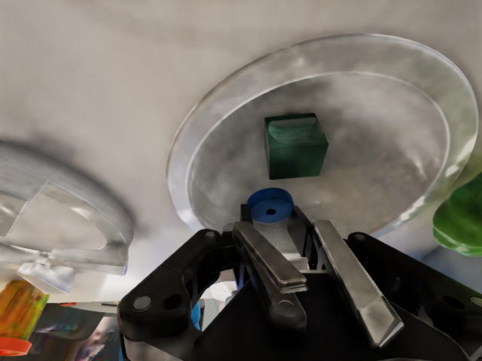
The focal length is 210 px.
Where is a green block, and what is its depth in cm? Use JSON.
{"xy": [291, 141], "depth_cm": 13.5}
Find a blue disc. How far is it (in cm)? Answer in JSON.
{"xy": [273, 198], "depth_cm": 14.6}
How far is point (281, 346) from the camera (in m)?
0.06
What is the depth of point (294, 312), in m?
0.06
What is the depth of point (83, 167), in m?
0.11
